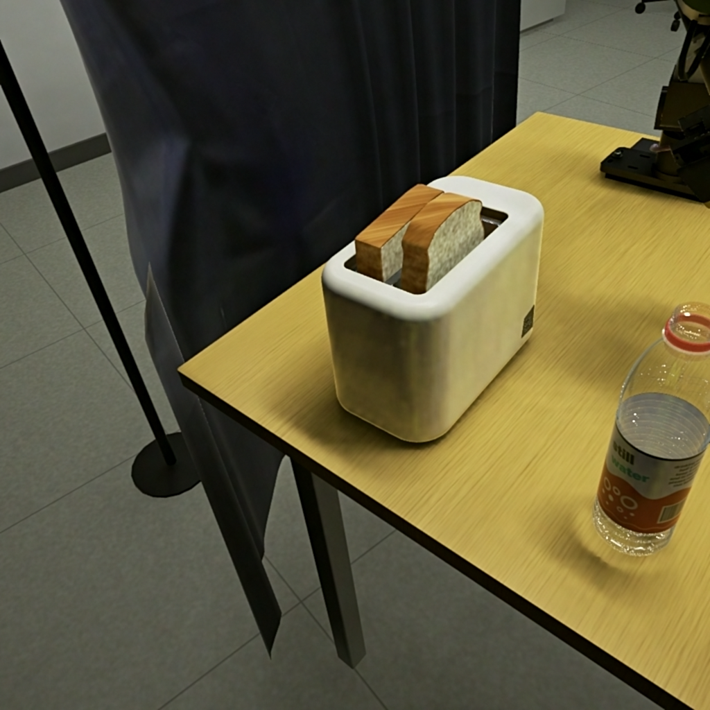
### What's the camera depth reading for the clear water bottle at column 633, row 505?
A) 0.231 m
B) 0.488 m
B) 0.488 m

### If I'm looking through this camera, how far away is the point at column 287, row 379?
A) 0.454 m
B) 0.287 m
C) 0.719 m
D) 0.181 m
C) 0.719 m

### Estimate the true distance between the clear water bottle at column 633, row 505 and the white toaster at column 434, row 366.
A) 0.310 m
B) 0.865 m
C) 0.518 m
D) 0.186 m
D) 0.186 m

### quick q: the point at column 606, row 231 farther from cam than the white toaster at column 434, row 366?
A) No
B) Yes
B) Yes

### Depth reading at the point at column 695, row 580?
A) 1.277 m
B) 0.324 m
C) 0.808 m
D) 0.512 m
D) 0.512 m

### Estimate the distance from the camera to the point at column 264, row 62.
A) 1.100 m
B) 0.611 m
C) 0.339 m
A) 1.100 m

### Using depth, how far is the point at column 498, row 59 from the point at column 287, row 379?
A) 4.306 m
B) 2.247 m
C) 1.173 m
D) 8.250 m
C) 1.173 m

